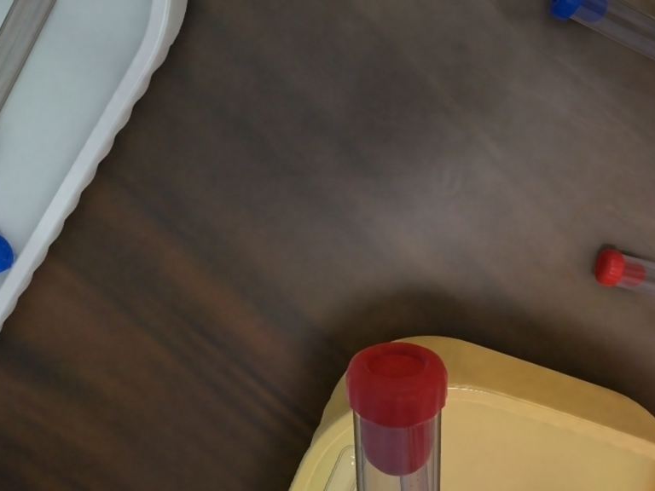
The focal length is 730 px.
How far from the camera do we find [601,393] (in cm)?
27.6

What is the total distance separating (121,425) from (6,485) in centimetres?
6.5

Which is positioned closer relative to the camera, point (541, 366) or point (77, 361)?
point (541, 366)

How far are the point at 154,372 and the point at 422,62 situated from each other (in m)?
0.166

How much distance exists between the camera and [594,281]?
0.280m

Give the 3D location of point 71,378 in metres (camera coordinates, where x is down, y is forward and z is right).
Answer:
(0.056, 0.311, -0.108)

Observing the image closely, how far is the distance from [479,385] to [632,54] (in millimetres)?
126

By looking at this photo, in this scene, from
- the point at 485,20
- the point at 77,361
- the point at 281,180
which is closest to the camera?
the point at 485,20

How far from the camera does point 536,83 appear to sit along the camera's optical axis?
257mm

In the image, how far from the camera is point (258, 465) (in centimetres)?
31.9

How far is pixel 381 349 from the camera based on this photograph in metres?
0.100

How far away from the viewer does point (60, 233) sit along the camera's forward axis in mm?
288

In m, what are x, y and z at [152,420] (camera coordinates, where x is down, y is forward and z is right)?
(0.075, 0.315, -0.075)

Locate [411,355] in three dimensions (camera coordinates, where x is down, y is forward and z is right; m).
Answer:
(0.015, 0.100, 0.012)

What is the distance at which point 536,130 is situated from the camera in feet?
0.860

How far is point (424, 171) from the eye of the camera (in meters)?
0.270

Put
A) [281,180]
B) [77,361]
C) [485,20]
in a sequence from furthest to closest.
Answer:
[77,361] → [281,180] → [485,20]

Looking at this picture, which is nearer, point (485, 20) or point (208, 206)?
point (485, 20)

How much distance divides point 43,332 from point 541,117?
0.705 feet

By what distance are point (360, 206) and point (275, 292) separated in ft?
0.162

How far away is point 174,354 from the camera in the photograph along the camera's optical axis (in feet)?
0.995

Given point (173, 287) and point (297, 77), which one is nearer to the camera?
point (297, 77)
